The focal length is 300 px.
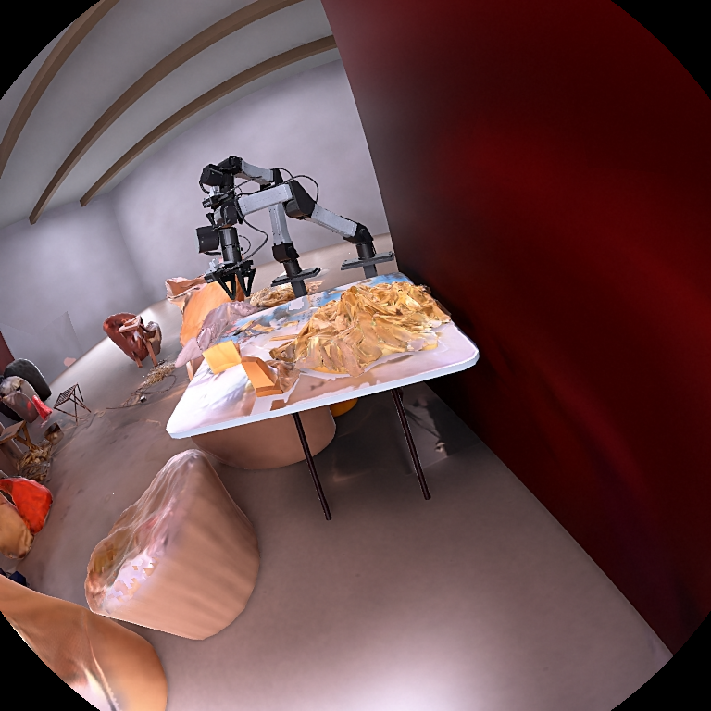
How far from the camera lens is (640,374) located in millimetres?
278

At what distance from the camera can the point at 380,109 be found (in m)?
0.61

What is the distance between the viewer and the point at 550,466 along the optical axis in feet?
1.74

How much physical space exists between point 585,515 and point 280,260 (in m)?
1.29

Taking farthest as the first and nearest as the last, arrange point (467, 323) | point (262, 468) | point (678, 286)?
point (262, 468) > point (467, 323) > point (678, 286)

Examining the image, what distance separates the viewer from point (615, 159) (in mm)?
202

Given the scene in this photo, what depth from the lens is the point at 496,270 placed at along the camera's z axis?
0.52 m

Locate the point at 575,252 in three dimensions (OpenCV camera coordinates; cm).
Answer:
(30.9, -14.5, 32.9)

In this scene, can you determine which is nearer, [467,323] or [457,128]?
[457,128]

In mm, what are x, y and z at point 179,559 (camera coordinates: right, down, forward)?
(-352, 408, 433)

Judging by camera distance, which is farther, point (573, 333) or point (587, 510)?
point (587, 510)

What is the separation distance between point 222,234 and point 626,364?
3.075 feet

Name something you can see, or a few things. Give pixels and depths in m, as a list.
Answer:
- orange-brown block (268, 373): 0.515 m
- red bag (45, 499): 0.925 m

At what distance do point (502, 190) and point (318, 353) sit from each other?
1.410 ft

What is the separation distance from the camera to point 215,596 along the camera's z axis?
486 millimetres

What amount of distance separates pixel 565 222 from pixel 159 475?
1047 millimetres

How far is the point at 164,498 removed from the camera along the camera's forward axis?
0.55 m

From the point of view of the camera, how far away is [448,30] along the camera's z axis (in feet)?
0.91
